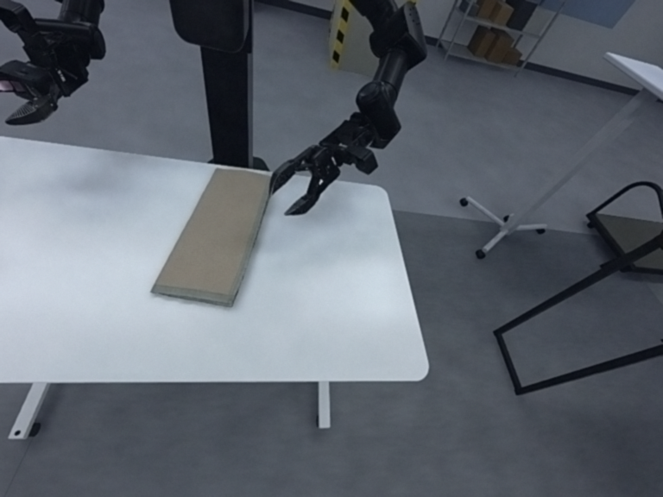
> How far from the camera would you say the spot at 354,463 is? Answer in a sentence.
The spot at 354,463 sits 117.4 centimetres from the camera.
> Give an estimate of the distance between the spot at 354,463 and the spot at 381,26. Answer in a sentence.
A string stretched from the spot at 354,463 to the spot at 381,26 would measure 148.6 centimetres.
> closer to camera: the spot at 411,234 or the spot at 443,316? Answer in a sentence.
Between the spot at 411,234 and the spot at 443,316, the one closer to the camera is the spot at 443,316.
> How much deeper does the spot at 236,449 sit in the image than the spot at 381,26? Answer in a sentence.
The offset in depth of the spot at 236,449 relative to the spot at 381,26 is 34.3 centimetres.
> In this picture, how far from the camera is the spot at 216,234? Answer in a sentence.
The estimated depth of the spot at 216,234 from the camera is 70.1 centimetres.
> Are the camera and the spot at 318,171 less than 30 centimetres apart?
no
